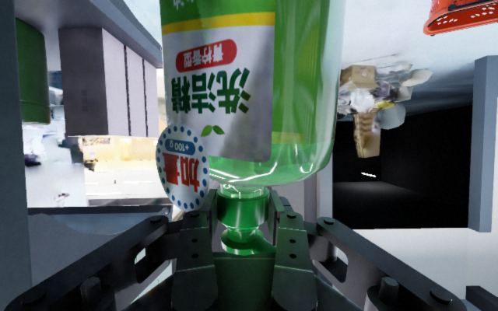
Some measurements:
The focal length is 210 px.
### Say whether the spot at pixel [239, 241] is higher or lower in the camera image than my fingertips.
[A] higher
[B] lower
B

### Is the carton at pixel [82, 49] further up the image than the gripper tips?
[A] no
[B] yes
B

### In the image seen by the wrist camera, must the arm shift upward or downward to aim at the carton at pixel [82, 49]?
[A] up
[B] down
A

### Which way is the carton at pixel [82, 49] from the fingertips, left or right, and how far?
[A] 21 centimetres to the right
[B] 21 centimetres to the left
B

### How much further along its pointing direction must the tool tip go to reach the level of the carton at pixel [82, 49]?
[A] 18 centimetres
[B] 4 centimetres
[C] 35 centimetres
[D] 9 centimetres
A

